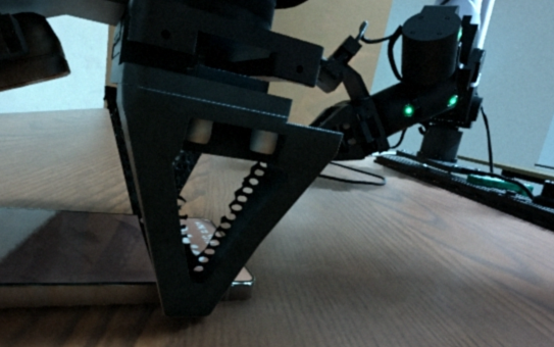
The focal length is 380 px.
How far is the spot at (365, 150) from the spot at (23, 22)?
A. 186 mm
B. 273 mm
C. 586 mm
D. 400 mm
D
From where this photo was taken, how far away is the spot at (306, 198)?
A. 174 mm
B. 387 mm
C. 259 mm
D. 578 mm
B
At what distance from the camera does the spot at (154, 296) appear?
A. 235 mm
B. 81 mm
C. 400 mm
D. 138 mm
D
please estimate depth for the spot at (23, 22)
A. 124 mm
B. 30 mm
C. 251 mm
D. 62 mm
A
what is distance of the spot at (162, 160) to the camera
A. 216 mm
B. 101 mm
B
